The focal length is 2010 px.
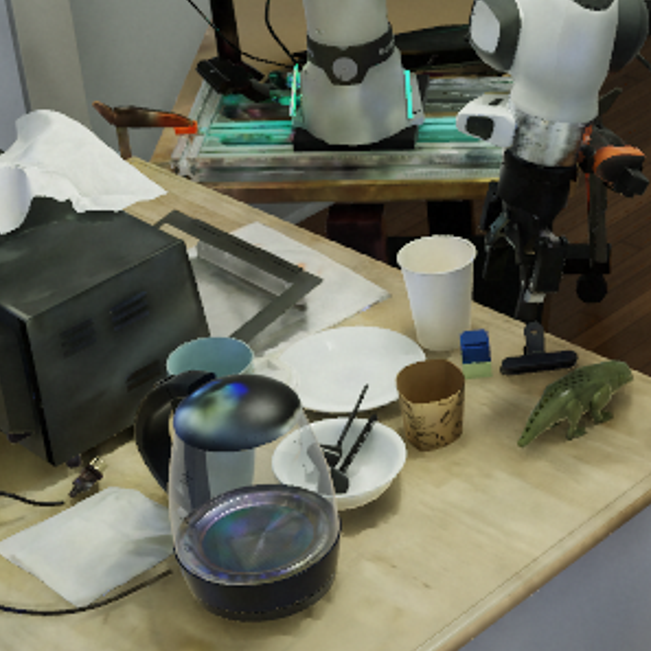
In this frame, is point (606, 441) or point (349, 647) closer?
point (349, 647)

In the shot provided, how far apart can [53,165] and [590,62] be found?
64.2cm

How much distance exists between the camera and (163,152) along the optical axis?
9.543 feet

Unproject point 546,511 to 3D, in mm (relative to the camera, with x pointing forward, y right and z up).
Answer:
(2027, 223, -188)

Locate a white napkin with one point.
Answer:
(112, 527)

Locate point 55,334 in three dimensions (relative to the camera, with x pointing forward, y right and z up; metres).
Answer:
(2.075, -0.279, -0.009)

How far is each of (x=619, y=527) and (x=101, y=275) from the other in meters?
0.594

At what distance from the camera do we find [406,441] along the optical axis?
7.065 feet

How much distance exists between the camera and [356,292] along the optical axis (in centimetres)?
241.5

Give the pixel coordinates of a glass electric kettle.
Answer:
[229,483]

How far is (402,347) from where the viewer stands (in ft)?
7.488

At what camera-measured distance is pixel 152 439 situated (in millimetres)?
1994

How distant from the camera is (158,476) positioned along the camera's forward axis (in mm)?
2002

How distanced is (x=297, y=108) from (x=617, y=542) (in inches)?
42.87

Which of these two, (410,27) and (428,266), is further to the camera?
(410,27)

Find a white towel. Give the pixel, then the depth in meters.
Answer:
[64,174], 2.235 meters

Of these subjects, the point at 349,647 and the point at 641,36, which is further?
the point at 641,36

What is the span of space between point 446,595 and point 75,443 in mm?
458

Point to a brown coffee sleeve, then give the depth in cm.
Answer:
[428,382], 218.4 cm

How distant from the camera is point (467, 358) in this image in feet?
7.309

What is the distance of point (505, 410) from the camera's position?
2184 mm

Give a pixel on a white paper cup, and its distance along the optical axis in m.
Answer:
(430, 270), 2.312 m
